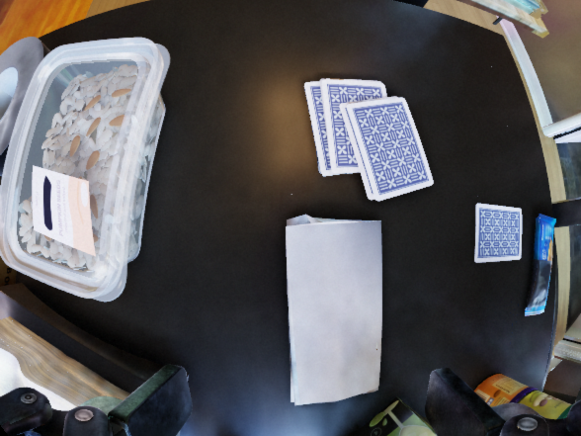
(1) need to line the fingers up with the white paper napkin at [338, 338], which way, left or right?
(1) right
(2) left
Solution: 1
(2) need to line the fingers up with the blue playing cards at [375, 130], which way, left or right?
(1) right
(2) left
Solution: 1
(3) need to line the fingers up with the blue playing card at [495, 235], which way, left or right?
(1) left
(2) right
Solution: 2
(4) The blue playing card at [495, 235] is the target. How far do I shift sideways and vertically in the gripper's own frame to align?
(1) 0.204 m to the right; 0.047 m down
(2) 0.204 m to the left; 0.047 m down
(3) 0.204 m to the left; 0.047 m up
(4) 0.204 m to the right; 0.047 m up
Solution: 4
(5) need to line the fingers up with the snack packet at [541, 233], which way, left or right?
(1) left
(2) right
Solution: 2
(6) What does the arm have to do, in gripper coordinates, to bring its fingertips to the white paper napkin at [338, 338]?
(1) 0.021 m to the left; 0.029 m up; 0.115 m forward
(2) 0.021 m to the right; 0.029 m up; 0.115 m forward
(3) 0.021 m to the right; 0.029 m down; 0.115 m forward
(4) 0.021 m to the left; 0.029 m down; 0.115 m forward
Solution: 3
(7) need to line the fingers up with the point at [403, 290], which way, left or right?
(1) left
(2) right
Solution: 2
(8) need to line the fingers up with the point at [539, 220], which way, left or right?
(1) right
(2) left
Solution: 1
